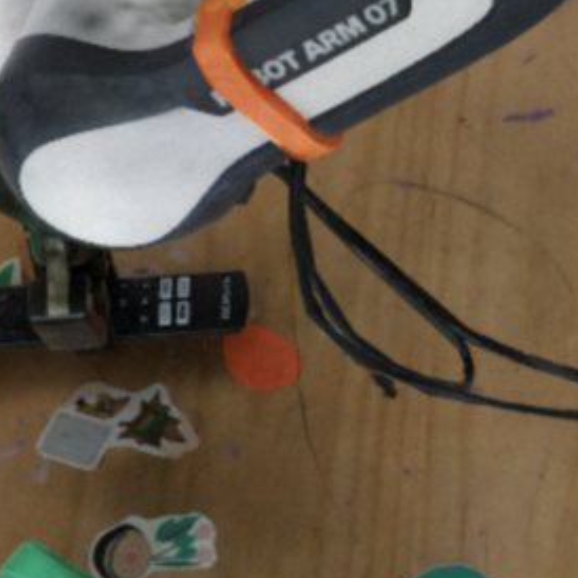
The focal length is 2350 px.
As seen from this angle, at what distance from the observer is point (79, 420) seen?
1.161 m

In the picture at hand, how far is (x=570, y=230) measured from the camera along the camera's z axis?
1195mm

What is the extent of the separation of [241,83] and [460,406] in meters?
0.374

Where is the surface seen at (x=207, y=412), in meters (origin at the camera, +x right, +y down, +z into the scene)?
(-0.040, 0.061, 1.156)

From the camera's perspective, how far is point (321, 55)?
796mm

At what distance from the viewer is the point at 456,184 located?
1.219 m

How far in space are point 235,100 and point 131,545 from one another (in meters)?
0.362

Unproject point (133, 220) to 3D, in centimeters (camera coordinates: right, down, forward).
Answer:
(-5.7, -2.5, 86.6)

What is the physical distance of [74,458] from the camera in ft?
3.768

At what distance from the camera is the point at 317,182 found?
123.0 cm

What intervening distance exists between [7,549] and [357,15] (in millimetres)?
434

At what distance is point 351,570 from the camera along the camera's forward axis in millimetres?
1097

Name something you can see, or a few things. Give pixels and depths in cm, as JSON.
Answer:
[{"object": "black remote control", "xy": [186, 302], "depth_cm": 116.5}]

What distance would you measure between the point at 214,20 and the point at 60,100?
0.230 ft

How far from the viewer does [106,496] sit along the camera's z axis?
3.721 ft
